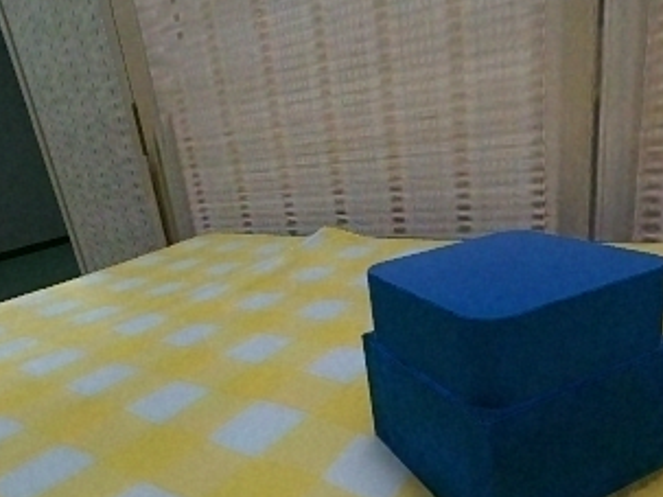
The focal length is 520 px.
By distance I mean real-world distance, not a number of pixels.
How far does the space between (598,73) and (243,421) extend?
1.151ft

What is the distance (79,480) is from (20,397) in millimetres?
97

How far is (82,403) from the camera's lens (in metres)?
0.229

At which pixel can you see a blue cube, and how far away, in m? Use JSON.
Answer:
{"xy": [493, 399], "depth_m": 0.108}

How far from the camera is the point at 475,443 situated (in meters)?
0.108

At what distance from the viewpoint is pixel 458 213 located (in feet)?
1.556

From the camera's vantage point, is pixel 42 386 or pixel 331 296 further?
pixel 331 296

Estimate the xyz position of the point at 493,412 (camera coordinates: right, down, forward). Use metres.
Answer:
(0.035, 0.037, 0.107)

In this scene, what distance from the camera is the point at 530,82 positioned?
0.420 meters

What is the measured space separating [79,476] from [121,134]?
63.3 cm

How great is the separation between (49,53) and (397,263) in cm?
89.1

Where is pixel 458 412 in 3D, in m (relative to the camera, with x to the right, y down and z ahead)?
(0.029, 0.039, 0.113)

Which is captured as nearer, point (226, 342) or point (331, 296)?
point (226, 342)

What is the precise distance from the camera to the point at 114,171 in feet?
2.601

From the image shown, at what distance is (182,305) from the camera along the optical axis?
352 mm

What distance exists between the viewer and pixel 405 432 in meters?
0.143

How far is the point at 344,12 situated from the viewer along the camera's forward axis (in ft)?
1.616
